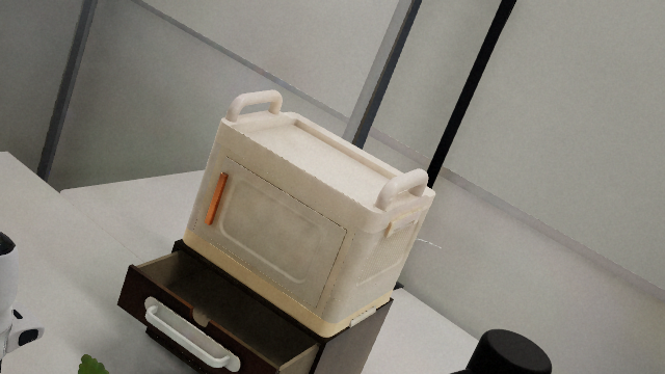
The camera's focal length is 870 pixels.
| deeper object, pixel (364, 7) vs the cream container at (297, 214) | pixel (364, 7) |
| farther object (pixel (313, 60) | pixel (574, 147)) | pixel (313, 60) |
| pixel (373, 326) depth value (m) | 1.7 |
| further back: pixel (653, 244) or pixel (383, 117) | pixel (383, 117) |
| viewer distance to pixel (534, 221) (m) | 2.1 |
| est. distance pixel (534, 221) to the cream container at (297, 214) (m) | 0.8 |
